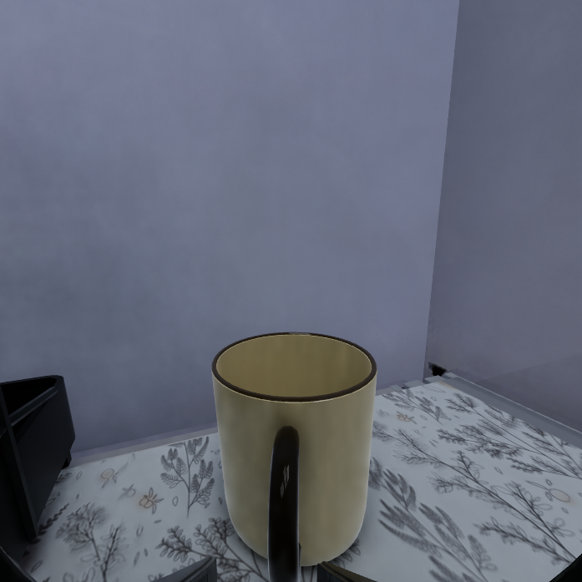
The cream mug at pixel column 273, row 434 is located 1.4 inches from the end effector's fingertips.
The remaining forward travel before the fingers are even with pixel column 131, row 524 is 2.6 inches.
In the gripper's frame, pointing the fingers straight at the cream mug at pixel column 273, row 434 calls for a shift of 0.2 inches right and 0.9 inches up.
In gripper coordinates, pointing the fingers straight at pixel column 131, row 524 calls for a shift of 2.9 inches left and 2.1 inches down.
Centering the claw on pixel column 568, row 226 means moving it 9.6 inches right and 4.8 inches up.
